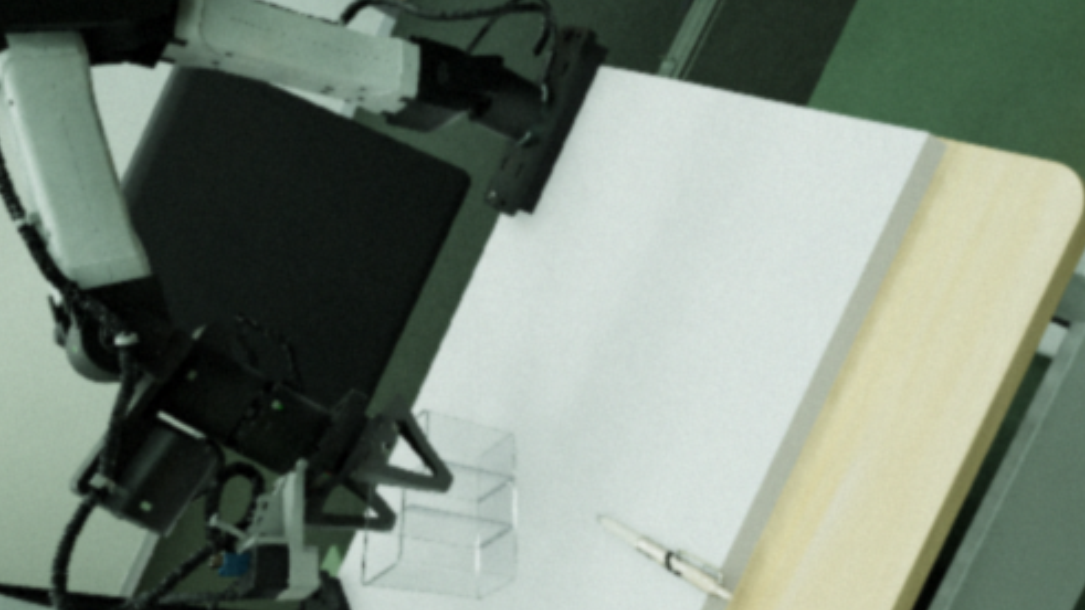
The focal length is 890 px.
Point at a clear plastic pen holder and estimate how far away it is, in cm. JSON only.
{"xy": [420, 527], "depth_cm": 66.6}
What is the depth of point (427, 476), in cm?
67.2
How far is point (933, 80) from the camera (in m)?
1.41
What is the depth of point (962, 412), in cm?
46.9
